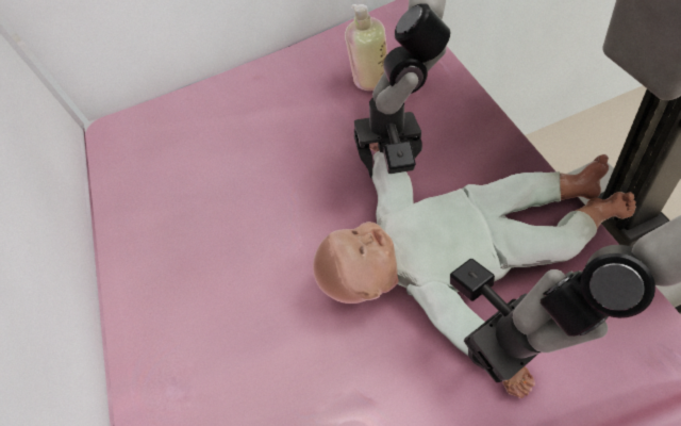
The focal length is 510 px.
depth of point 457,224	0.801 m
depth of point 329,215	0.928 m
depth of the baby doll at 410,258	0.776 m
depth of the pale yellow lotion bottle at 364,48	0.999 m
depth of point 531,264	0.769 m
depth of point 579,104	1.868 m
